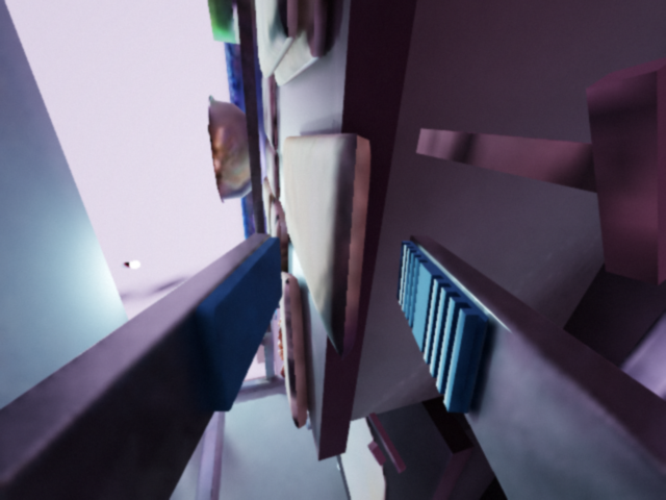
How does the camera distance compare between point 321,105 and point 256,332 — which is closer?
point 256,332

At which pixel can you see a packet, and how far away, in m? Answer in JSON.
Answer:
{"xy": [328, 232], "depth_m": 0.107}

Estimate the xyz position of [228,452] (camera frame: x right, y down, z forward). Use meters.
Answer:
(-0.441, 0.853, 1.086)

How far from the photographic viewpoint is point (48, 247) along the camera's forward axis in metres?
1.107

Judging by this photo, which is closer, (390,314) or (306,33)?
(306,33)

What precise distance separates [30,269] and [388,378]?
1.453m

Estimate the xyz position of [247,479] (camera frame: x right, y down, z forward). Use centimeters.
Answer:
(-33.7, 89.9, 101.0)

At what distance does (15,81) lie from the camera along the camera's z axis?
1.010 m

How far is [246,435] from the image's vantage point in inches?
45.12

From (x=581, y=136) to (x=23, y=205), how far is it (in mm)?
1614

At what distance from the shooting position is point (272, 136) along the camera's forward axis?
0.383 m

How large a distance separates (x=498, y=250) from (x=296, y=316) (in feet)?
0.680

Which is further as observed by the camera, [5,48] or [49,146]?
[49,146]

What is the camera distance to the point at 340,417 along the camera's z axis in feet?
0.792

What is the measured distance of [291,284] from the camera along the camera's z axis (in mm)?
276

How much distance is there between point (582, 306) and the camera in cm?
31.1

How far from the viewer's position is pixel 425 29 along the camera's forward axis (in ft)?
0.440

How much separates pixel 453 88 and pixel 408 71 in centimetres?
3.2
